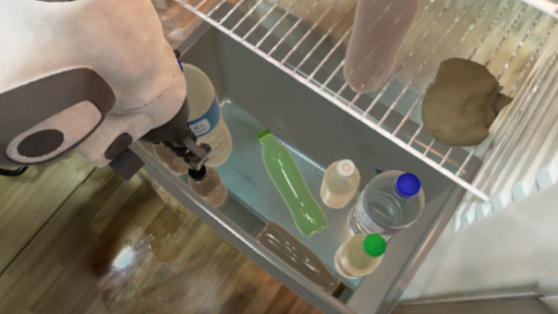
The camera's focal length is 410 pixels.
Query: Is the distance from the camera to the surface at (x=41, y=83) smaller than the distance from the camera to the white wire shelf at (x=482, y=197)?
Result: yes
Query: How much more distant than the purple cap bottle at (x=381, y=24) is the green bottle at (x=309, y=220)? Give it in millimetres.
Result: The green bottle at (x=309, y=220) is 368 mm farther back.
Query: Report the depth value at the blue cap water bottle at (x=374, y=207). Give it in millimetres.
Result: Looks like 573 mm.
